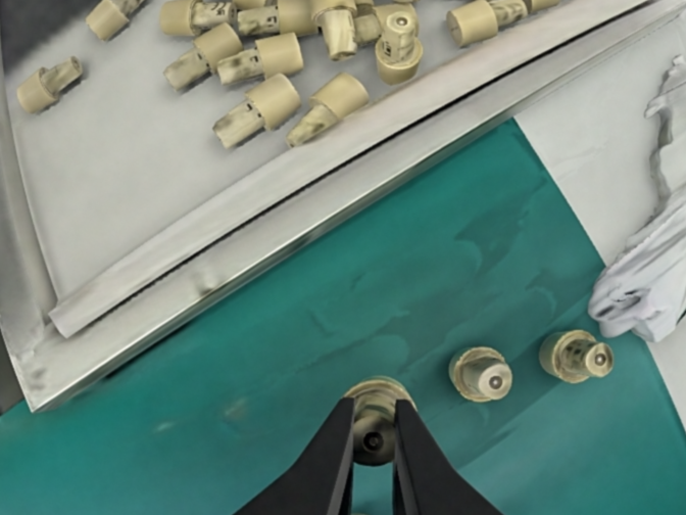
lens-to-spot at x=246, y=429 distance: 19.4 centimeters
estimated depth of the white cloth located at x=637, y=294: 17.6 centimeters
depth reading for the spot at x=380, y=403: 10.9 centimeters
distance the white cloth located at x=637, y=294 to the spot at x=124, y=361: 23.4 centimeters
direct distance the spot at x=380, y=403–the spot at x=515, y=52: 15.7 centimeters
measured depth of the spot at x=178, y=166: 20.7 centimeters
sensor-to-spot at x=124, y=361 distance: 19.3 centimeters
